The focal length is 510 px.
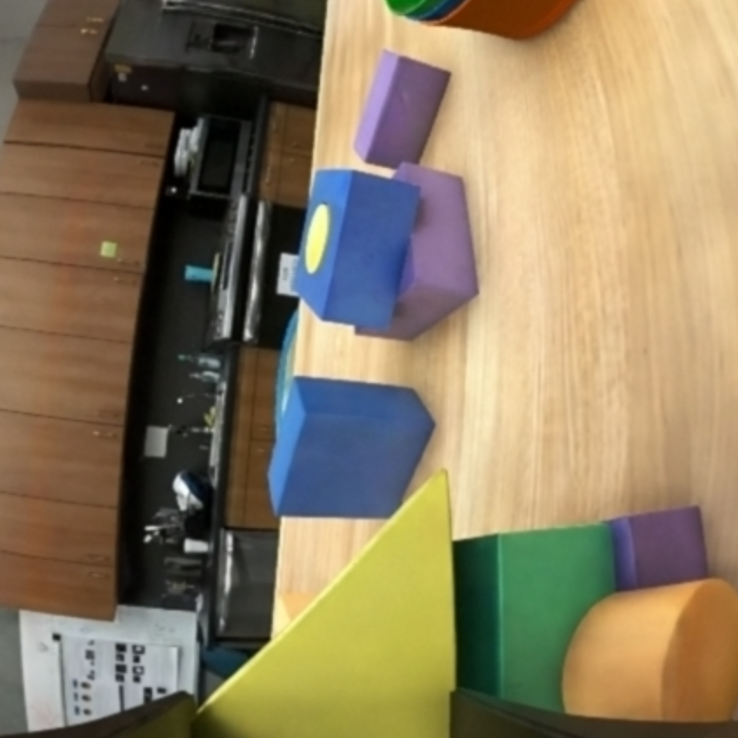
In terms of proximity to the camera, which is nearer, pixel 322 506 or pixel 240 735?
pixel 240 735

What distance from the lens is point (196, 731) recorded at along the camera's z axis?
72mm

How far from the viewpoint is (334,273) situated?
0.782 ft

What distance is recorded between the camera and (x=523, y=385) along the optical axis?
0.212 m

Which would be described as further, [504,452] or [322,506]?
[322,506]

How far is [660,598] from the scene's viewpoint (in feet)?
0.291

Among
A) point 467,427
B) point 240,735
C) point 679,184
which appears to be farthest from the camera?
point 467,427

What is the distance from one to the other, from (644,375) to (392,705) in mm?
127

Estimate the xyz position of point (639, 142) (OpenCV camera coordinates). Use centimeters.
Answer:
(10.0, -8.0, 15.5)

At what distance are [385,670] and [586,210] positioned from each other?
0.174 meters

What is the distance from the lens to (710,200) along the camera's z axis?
128mm

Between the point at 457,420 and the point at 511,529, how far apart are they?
0.069 meters

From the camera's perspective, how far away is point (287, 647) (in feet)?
0.267

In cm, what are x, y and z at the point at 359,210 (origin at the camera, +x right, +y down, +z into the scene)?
(-0.4, -7.4, 23.1)

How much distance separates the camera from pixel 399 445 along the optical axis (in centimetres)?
27.6

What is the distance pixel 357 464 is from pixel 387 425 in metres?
0.029

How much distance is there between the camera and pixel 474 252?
10.12 inches
